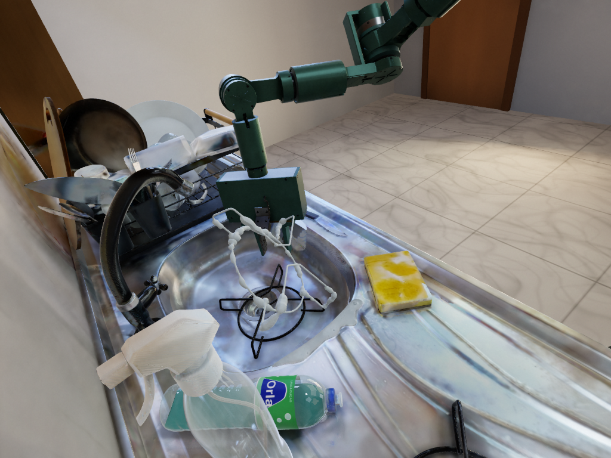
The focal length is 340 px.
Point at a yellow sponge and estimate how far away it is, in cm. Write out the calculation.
Pixel: (404, 288)
Edges: (370, 286), (422, 277)
Span in pixels = sqrt((422 - 370)**2 + (286 - 277)**2) = 53 px
Actual span ~ 8.2 cm
Distance from the camera = focal length * actual span / span in pixels = 340 * 8.2 / 53 = 52.6 cm
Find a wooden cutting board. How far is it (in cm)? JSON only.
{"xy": [64, 171], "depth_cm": 61.5}
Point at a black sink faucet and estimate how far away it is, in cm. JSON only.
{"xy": [109, 261], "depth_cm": 46.3}
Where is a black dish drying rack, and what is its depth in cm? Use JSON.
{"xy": [154, 226], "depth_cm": 69.0}
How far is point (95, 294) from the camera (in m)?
0.644
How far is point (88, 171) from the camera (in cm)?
71.0
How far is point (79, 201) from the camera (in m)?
0.565
